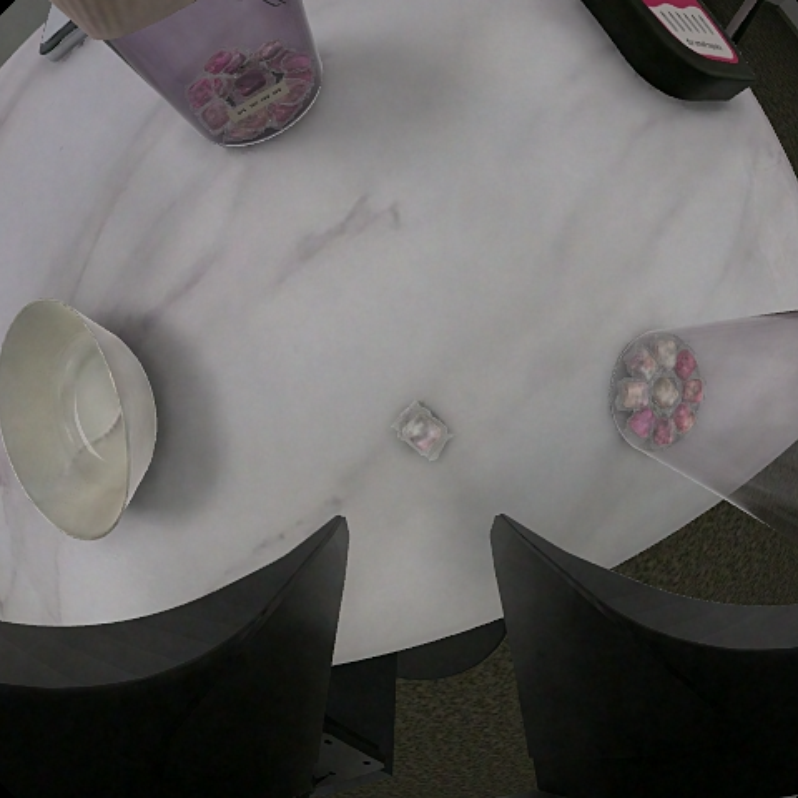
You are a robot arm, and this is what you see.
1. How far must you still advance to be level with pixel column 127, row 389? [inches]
Something like 1.9 in.
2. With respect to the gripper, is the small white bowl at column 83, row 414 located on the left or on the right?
Easy: left.
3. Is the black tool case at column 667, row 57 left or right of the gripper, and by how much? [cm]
Looks like 14.7 cm right.
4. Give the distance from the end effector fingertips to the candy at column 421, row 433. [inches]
approx 2.5 in
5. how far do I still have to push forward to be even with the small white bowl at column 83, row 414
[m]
The small white bowl at column 83, row 414: 0.069 m.
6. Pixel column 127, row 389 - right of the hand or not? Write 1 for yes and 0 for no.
0
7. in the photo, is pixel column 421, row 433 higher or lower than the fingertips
Pixel column 421, row 433 is higher in the photo.
